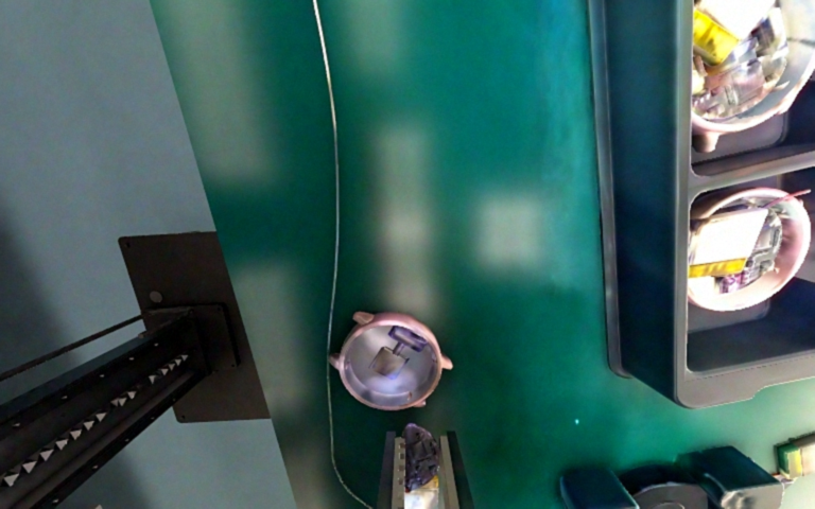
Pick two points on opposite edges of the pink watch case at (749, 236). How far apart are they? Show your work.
Real span ≈ 4.5 cm
Endpoints: (749, 186), (749, 306)
Span in pixels = 306 - 186 = 120 px
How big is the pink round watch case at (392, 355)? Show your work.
Real span ≈ 4.4 cm
Endpoints: (359, 400), (419, 319)
Span in pixels = sqrt((419 - 359)^2 + (400 - 319)^2) = 101 px
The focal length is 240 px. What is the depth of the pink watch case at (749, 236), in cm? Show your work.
Depth = focal length * real span / span in pixels = 240 * 4.5 / 120 = 9.0 cm
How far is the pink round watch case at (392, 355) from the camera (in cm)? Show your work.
Depth = focal length * real span / span in pixels = 240 * 4.4 / 101 = 10.5 cm
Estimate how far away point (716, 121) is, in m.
0.080
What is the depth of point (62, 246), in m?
0.856
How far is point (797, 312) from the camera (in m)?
0.092
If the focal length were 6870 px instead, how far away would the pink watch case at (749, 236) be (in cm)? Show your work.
Depth = focal length * real span / span in pixels = 6870 * 4.5 / 120 = 257.6 cm
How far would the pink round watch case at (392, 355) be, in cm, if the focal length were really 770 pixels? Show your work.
Depth = focal length * real span / span in pixels = 770 * 4.4 / 101 = 33.5 cm
